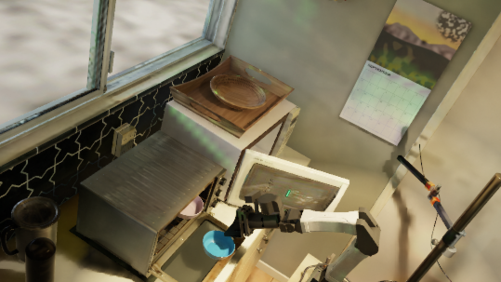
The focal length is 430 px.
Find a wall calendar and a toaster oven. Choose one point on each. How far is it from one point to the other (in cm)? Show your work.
Wall calendar: pixel (411, 33), depth ≈ 178.2 cm
Toaster oven: pixel (133, 184), depth ≈ 139.9 cm
Gap in the image plane ≈ 120.2 cm
Depth gap = 178.2 − 139.9 = 38.3 cm
Distance = √(gap in the image plane² + depth gap²) = √(120.2² + 38.3²) = 126.2 cm
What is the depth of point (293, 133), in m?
2.26
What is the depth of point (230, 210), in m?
1.81
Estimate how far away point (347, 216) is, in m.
1.36
